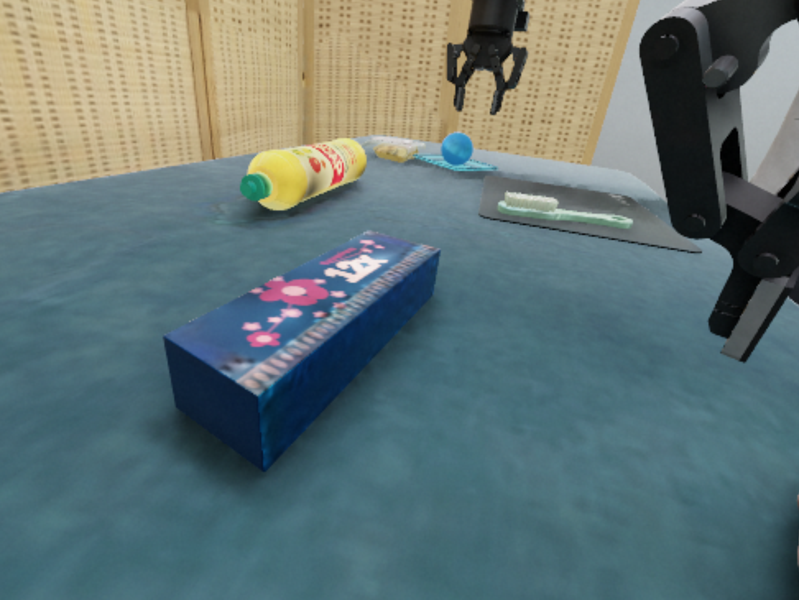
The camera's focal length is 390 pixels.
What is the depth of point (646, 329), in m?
0.26
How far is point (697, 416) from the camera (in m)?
0.19
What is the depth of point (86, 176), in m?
0.65
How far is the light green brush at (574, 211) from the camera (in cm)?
47.5
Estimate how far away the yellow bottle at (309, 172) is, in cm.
39.8
